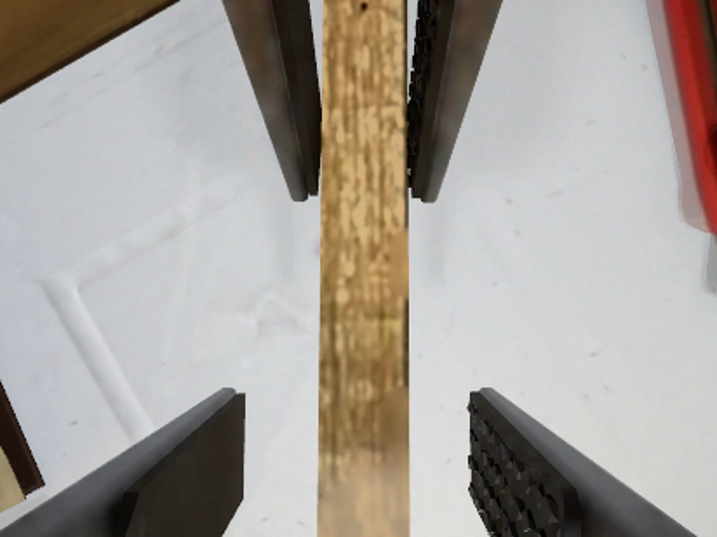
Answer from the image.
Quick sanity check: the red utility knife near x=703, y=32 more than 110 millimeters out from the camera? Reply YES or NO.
YES

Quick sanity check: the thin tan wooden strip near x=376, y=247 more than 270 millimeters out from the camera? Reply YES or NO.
NO

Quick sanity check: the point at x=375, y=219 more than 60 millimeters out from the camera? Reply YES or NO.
YES

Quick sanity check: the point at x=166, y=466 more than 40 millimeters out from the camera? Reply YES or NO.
YES

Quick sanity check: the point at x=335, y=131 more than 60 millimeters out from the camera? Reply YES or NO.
YES

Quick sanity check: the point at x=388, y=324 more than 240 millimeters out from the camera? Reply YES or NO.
NO

